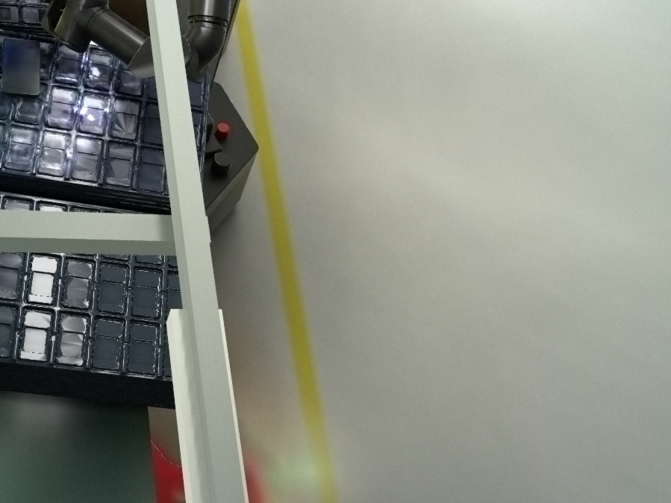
the dark phone located at column 22, row 58 → the spot at pixel column 206, row 348 length:
145 centimeters
viewer distance to the dark phone located at column 22, row 58:
262 centimeters
dist the spot at pixel column 176, row 27 to the spot at pixel column 150, row 317:
88 centimeters
viewer distance to the spot at pixel column 107, row 106:
262 centimeters
